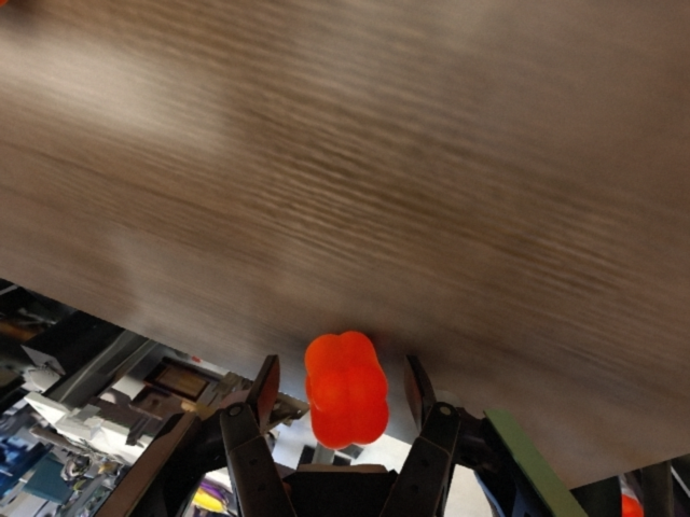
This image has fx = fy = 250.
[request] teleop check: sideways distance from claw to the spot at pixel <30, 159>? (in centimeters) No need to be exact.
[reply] 18 centimeters left
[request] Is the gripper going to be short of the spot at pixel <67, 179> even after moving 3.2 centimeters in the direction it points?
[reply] no
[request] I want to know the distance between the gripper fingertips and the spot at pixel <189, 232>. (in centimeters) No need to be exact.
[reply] 12 centimeters
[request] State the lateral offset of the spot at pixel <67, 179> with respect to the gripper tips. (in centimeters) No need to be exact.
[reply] 16 centimeters left
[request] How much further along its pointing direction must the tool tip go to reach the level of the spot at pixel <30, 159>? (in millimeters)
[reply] 15 millimeters
